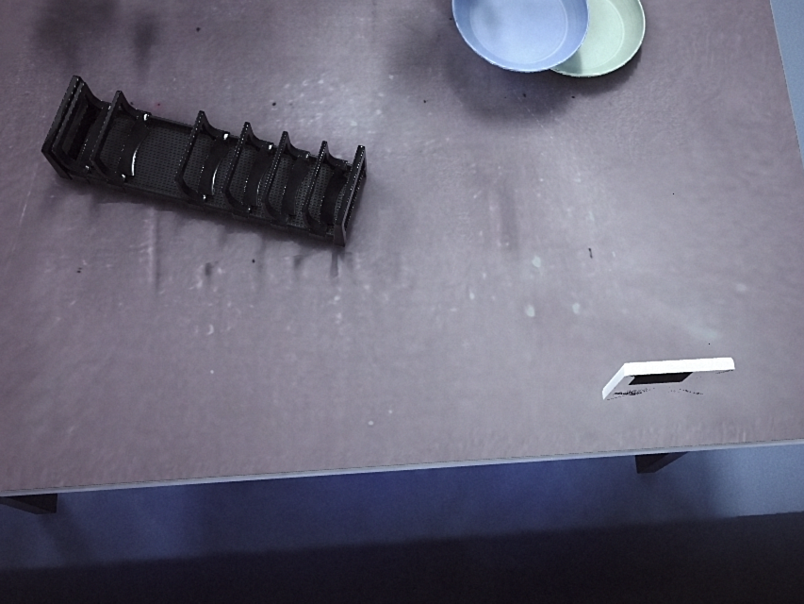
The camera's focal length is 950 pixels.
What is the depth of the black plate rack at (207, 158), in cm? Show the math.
Real size ≈ 40.6 cm
Opposite edges: (52, 122), (356, 197)
Size in pixels = √((356 - 52)² + (197 - 122)²) = 313 px
Depth = focal length · real size / size in pixels = 950 · 40.6 / 313 = 123.2 cm
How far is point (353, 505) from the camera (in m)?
1.928
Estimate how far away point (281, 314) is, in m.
1.256
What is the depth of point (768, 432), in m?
1.259
